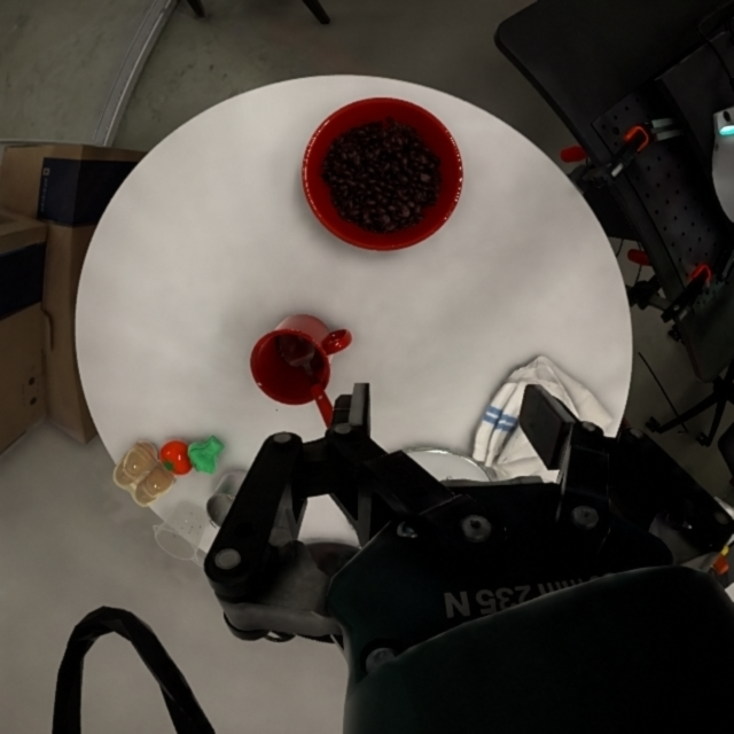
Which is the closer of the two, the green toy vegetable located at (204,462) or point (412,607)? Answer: Point (412,607)
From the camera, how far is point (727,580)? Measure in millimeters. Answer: 718 mm
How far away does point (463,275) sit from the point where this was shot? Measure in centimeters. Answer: 44 cm
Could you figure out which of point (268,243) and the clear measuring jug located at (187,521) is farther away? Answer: The clear measuring jug located at (187,521)
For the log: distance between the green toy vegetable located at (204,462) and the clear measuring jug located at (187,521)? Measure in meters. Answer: 0.16 m
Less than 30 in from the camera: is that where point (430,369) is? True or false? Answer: True
